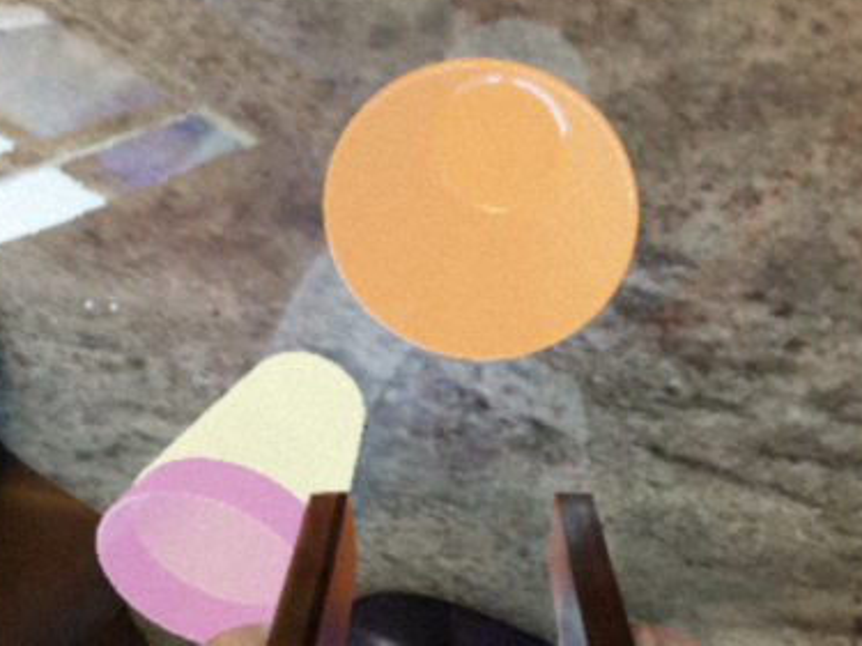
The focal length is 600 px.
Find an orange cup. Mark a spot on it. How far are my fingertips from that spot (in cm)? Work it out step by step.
Where the fingertips would meet: pixel (448, 525), depth ≈ 11.9 cm
Orange cup: pixel (437, 157), depth ≈ 22.3 cm
Forward = object depth − fingertip depth = 22.3 − 11.9 = 10.4 cm
Right of the fingertips ≈ -0.3 cm
Down from the fingertips ≈ -10.0 cm
Distance = √(forward² + right² + down²) = √(10.4² + (-0.3)² + (-10.0)²) = 14.4 cm
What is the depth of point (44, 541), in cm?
34.2
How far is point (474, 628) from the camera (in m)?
0.34
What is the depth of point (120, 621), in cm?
39.8
